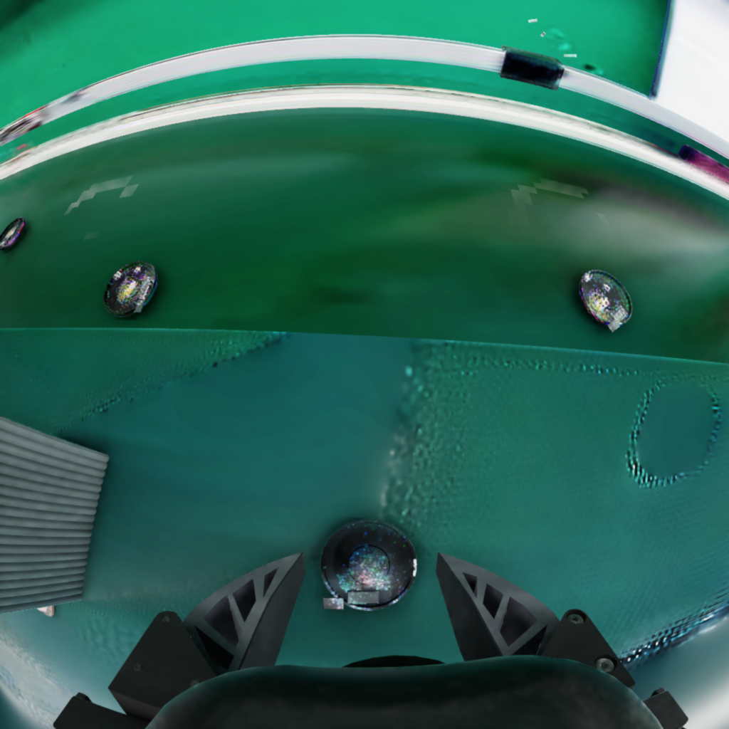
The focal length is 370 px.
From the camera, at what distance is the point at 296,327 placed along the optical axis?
0.665ft

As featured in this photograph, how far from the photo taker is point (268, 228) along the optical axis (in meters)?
0.234

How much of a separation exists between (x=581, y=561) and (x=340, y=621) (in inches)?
4.93

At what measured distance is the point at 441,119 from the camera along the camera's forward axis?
0.295 metres

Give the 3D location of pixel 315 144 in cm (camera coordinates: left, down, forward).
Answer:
(4.2, -18.6, 27.4)

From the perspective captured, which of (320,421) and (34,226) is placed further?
(34,226)

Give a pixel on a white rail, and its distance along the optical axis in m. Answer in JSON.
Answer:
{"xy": [132, 80], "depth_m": 0.252}

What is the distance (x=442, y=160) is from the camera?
0.266m

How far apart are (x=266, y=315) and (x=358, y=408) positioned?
0.076 metres

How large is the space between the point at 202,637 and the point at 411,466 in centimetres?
12.1

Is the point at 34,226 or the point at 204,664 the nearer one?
the point at 204,664

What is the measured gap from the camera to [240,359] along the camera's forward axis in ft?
0.640

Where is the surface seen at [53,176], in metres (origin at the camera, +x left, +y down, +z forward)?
(0.373, -0.226, 0.290)

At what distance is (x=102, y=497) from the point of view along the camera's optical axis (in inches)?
6.36

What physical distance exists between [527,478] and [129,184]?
386 millimetres

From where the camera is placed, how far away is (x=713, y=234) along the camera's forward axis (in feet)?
0.838

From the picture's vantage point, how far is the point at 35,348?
199mm
